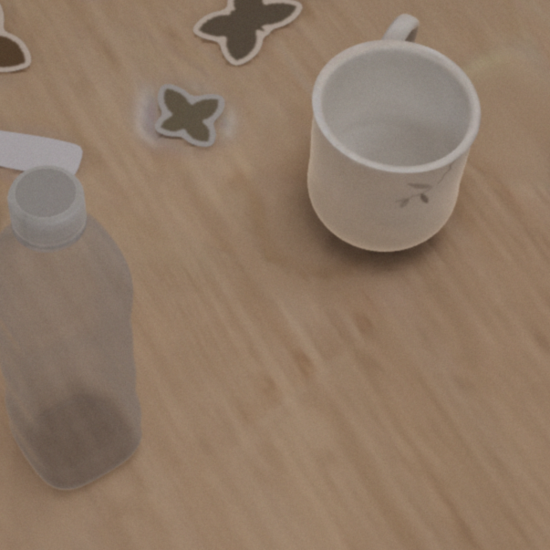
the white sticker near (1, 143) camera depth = 98.9 cm
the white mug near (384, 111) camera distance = 95.5 cm
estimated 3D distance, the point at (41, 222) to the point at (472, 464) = 31.0 cm
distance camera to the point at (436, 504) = 86.9 cm
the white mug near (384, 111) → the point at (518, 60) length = 13.8 cm
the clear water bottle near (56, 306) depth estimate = 72.1 cm
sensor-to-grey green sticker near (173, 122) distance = 100.4 cm
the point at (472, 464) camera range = 88.4 cm
